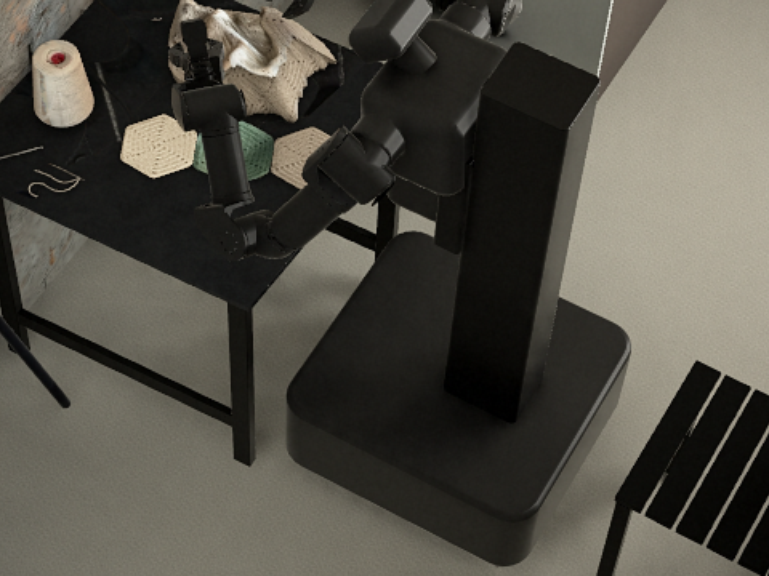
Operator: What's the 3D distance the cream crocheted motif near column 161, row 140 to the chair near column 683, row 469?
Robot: roughly 129 cm
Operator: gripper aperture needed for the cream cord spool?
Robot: roughly 11 cm
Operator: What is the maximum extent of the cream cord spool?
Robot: roughly 18 cm
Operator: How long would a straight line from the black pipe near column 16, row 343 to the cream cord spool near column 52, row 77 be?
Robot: roughly 63 cm
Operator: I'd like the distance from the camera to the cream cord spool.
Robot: roughly 430 cm
